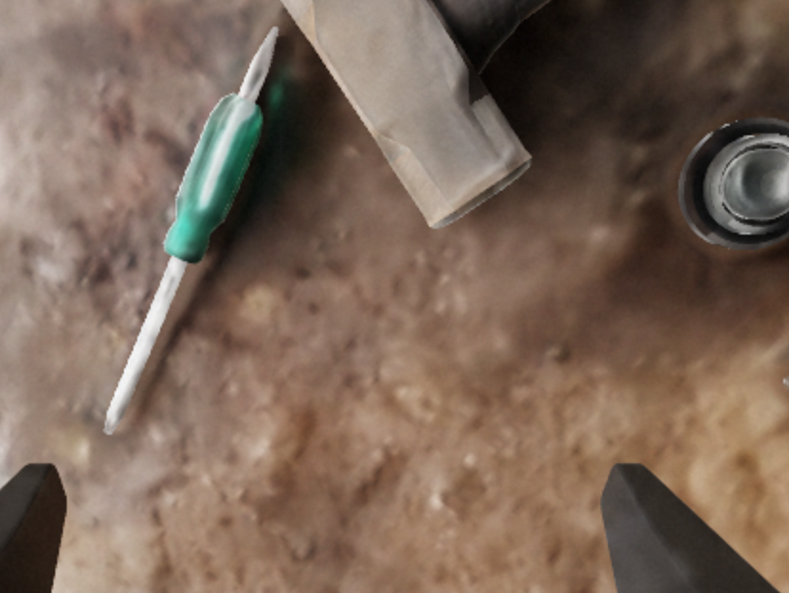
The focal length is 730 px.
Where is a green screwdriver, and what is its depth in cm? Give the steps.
Location: (202, 216)
Endpoints: (106, 433), (276, 26)
Size in pixels = √((276 − 106)² + (433 − 26)²) = 441 px
Real size ≈ 16.3 cm
Distance from the camera = focal length × real size ÷ size in pixels = 730 × 16.3 ÷ 441 = 27.0 cm
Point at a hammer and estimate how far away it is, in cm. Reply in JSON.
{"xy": [439, 31], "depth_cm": 21.8}
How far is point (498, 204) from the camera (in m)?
0.261
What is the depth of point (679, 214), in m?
0.250
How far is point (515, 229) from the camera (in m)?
0.261
